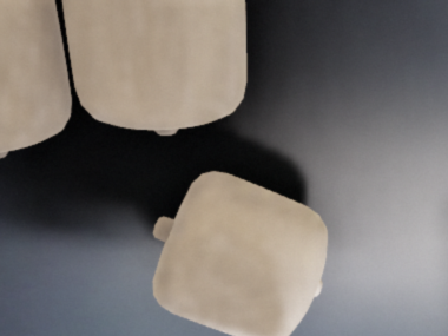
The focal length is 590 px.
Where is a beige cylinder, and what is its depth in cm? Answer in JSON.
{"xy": [268, 242], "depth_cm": 11.9}
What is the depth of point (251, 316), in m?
0.121
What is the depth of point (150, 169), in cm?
14.2
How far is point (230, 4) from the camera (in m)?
0.103
